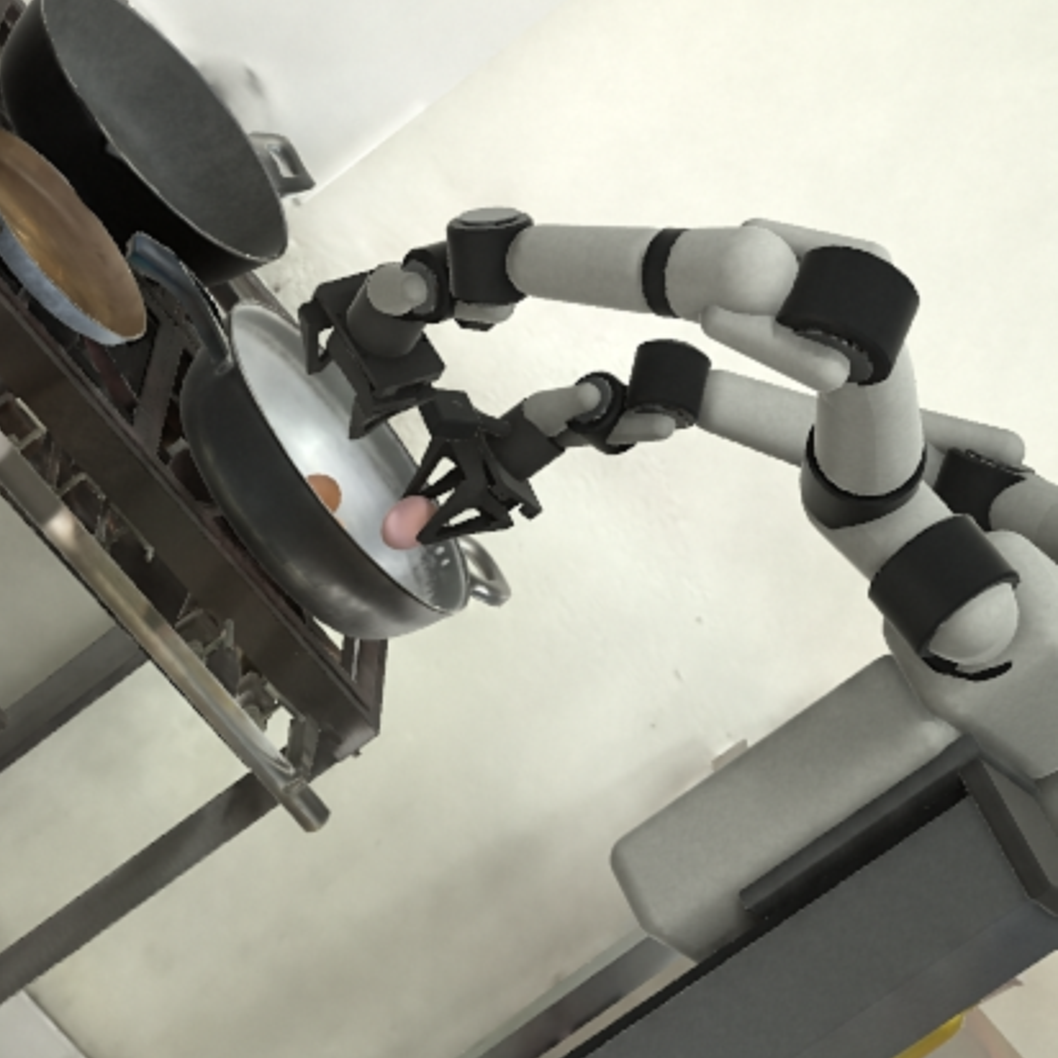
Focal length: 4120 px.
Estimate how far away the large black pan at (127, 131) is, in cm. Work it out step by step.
Physical size ≈ 32.1 cm
Endpoints: (10, 33), (278, 259)
Size in the image = √((278 − 10)² + (259 − 33)²) = 351 px
Depth = focal length × physical size / size in the image = 4120 × 32.1 / 351 = 376.8 cm
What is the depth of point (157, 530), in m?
3.391
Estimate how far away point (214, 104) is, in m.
3.817
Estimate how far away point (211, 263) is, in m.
3.600
